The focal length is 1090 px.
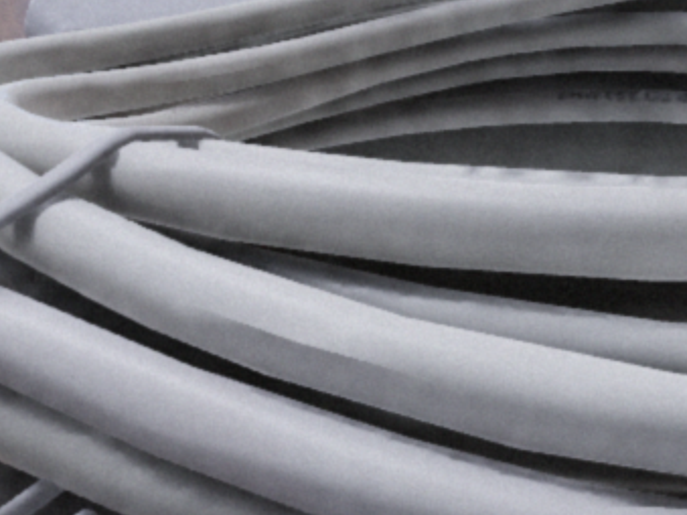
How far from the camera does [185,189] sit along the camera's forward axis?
0.063 metres

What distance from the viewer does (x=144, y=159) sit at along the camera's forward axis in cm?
6.6

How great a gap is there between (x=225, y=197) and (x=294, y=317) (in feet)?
0.035

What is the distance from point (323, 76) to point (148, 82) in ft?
0.092

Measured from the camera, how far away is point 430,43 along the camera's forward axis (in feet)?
0.510

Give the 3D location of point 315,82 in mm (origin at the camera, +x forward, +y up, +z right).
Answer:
(147, 24, -4)

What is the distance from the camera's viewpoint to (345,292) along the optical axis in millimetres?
59

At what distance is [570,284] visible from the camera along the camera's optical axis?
64 millimetres

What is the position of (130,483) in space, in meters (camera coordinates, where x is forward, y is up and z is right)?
(0.057, -0.011, -0.010)

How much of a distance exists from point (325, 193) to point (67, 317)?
15 mm

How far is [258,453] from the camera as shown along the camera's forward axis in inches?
2.07

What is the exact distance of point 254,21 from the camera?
144mm

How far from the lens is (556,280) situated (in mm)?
64
